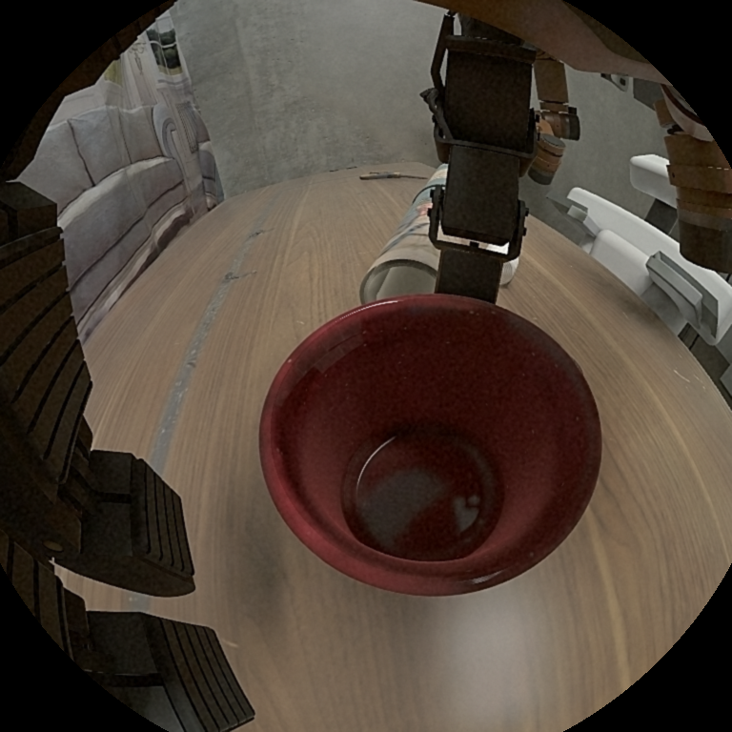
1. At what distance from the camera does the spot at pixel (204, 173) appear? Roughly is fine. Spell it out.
Sixty-seven centimetres
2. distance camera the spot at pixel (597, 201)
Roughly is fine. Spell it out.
Forty-five centimetres
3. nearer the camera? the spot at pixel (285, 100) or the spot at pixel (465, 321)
The spot at pixel (465, 321)
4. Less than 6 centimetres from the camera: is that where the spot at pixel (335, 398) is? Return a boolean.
False
